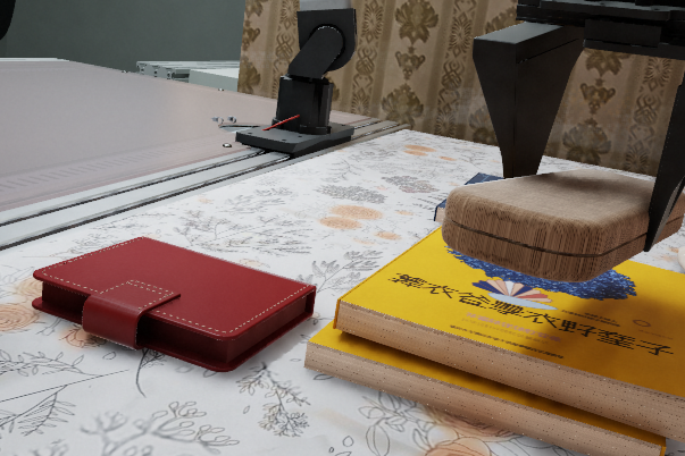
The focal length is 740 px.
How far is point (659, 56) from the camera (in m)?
0.274
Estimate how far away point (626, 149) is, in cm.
106.7
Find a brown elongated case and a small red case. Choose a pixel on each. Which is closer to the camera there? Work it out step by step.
Brown elongated case: pixel (587, 237), depth ≈ 24.2 cm
Small red case: pixel (124, 285), depth ≈ 32.4 cm
Comparison: 24.2 < 32.4
Answer: brown elongated case
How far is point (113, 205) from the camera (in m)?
0.511
